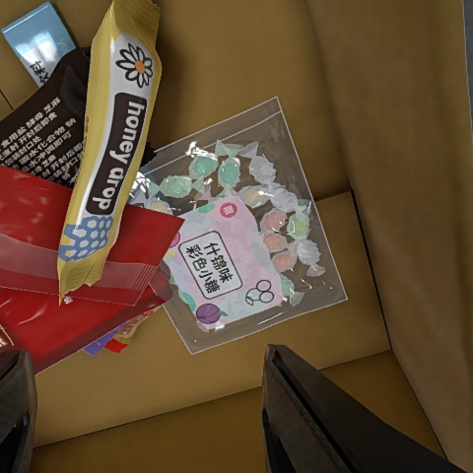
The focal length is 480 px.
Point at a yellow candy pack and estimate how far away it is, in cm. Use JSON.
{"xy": [124, 43], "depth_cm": 16.1}
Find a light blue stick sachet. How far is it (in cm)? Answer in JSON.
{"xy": [47, 38], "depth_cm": 18.8}
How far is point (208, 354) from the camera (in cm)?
29.4
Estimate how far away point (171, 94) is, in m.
0.205
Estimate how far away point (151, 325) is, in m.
0.279
